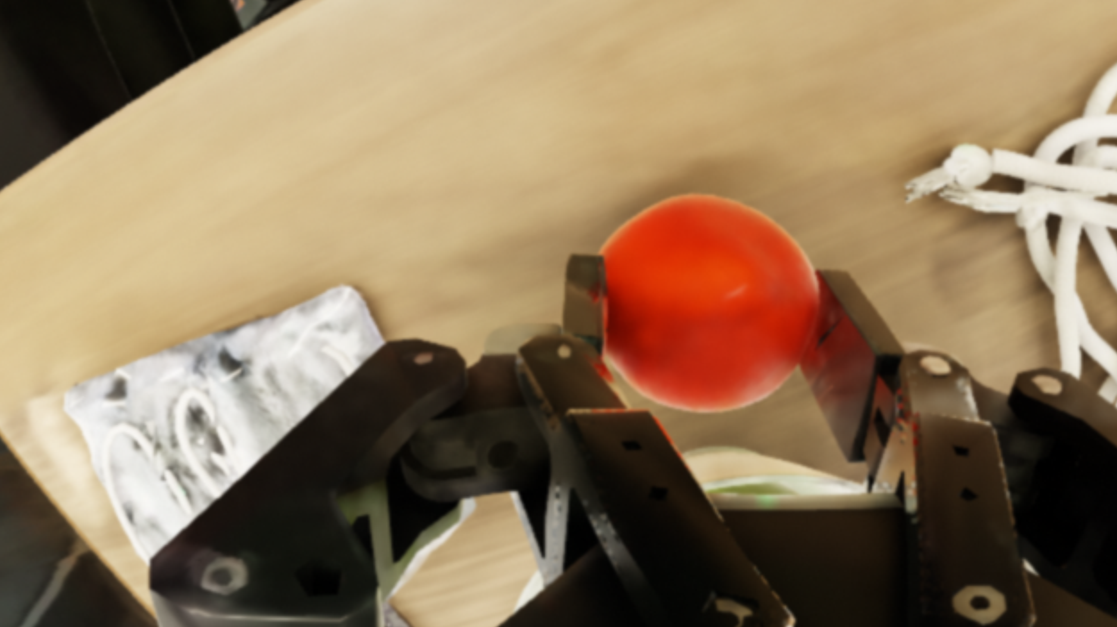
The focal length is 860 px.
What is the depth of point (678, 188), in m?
0.219
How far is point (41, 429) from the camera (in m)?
0.256
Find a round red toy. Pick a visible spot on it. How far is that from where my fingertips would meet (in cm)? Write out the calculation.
Where the fingertips would meet: at (702, 302), depth: about 17.1 cm
Round red toy: at (746, 320), depth: about 14.1 cm
Forward = object depth - fingertip depth = 14.1 - 17.1 = -3.0 cm
Right of the fingertips: about 0.3 cm
Down from the fingertips: about 0.0 cm
Total distance = sqrt(forward^2 + right^2 + down^2) = sqrt((-3.0)^2 + 0.3^2 + 0.0^2) = 3.0 cm
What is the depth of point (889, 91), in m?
0.208
